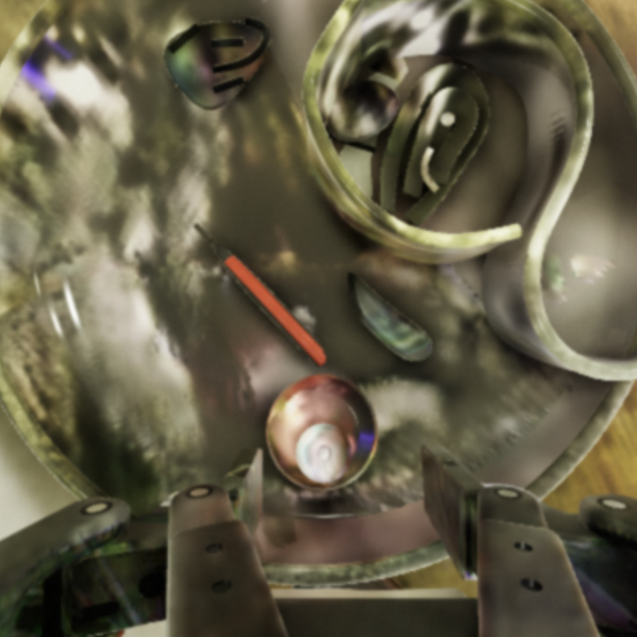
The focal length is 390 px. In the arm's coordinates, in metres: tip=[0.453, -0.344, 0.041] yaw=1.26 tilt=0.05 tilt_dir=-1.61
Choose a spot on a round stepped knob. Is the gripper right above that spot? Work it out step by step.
Round stepped knob: at (313, 416)
Where the gripper would land: (343, 452)
Offset right in the picture ≈ -0.012 m
Offset up in the picture ≈ 0.012 m
Picture right, in the arm's axes = (cos(yaw), sin(yaw)) = (cos(1.26), sin(1.26)) = (0.306, 0.952)
Picture up, in the arm's axes = (-sin(yaw), cos(yaw)) = (-0.952, 0.306)
Move = offset right × picture right + offset up × picture up = -0.012 × (0.306, 0.952) + 0.012 × (-0.952, 0.306) = (-0.015, -0.008) m
Goal = tip + move = (0.453, -0.344) + (-0.015, -0.008) = (0.438, -0.352) m
Distance to move = √((-0.015)² + (-0.008)²) = 0.017 m
Lined up (within 0.02 m)? 0.017 < 0.02, so yes
